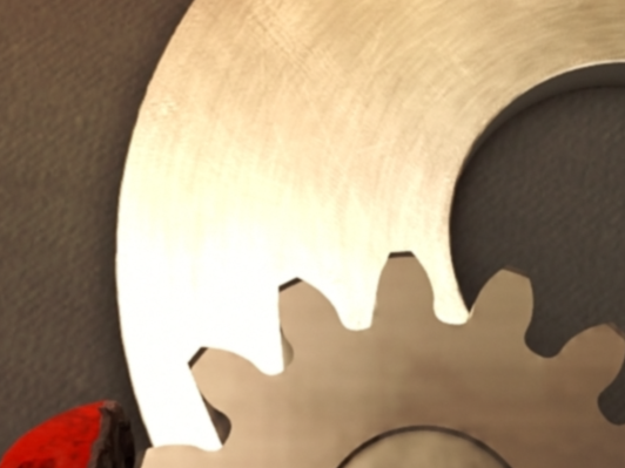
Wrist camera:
**Question:** Report the point-to-point distance between the silver gear located at 492,432 and point 39,214. In centimetres, please. Number only.
**Answer:** 9.7

**Question:** Is the silver gear located at 492,432 farther from the camera than point 517,101, or is it the other way around?
**Answer:** point 517,101

**Question:** i need the depth for point 398,278
In centimetres, please. Number only.
**Answer:** 9.3

**Question:** Tell me the distance between the camera and point 429,205. In centimetres, please. Number only.
**Answer:** 16.3

**Question:** What's the distance from my viewpoint to point 39,214? In centimetres, please. Number only.
**Answer:** 17.1

**Question:** How far does point 150,43 lie from the point of view of this shot? In centimetres, please. Number only.
**Answer:** 17.9

